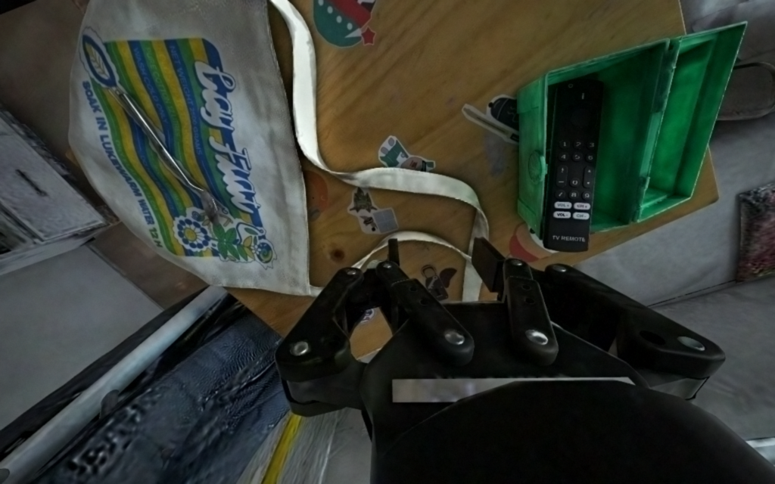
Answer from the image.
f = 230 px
[request] Of the bag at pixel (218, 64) and the black remote control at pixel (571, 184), which do my fingertips lie closer to?
[reply] The nearer one: the black remote control.
[request] Compared with the jaws, is pixel (113, 108) on the left or the right?
[reply] Going by the photo, left.
[request] Along the approach direction, how far is pixel (205, 105) past the fingertips?
[reply] It's 5.3 in.
[request] How much reach is still needed along the approach axis to get level with pixel (113, 108)?
[reply] Roughly 5.8 in ahead of the tips.
[request] I need to line up with pixel (205, 105). How far sideways?
[reply] Close to 9.2 in to the left.
[request] Which vertical way does the arm shift, in its camera's picture, to aim straight at pixel (205, 105)?
[reply] Up, as the camera sees it.
